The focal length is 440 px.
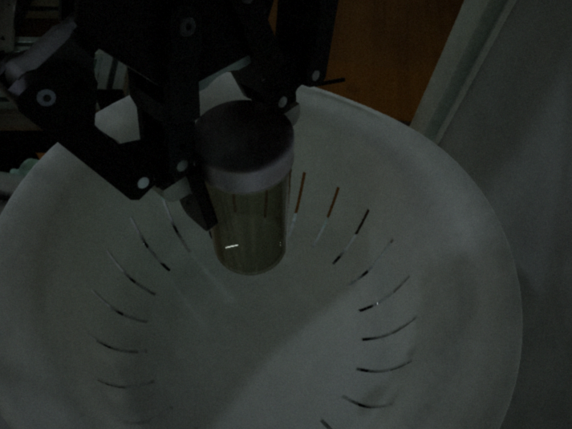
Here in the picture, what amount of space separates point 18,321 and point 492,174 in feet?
1.080

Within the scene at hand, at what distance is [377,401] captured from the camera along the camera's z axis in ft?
0.962

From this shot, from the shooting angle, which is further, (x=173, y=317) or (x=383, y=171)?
(x=173, y=317)

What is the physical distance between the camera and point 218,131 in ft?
0.619

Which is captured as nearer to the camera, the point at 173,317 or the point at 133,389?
the point at 133,389

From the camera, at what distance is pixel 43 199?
245 millimetres

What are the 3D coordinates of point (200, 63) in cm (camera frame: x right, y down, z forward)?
(-3.1, -5.5, 16.1)

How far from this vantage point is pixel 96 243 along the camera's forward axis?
0.939 feet

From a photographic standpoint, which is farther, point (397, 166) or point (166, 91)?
point (397, 166)

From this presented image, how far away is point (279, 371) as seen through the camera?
1.123 ft

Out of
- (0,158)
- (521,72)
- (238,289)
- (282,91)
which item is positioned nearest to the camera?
(282,91)

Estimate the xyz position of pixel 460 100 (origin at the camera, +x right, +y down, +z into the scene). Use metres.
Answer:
(0.174, -0.114, 0.446)

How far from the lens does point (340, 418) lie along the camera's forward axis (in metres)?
0.308

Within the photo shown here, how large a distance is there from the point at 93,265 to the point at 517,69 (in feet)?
1.085

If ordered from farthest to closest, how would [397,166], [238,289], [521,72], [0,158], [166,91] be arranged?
[0,158], [238,289], [521,72], [397,166], [166,91]

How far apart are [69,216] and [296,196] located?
17.8cm

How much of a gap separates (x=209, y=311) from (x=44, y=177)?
0.169 meters

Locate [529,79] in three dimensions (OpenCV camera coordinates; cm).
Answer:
(16.9, -9.4, 31.0)

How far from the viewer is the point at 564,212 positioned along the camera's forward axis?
249mm

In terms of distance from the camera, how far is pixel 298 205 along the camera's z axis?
5.251 ft

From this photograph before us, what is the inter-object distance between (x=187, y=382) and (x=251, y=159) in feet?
0.711

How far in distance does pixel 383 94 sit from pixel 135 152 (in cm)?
192.2

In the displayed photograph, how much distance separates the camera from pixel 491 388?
0.205m
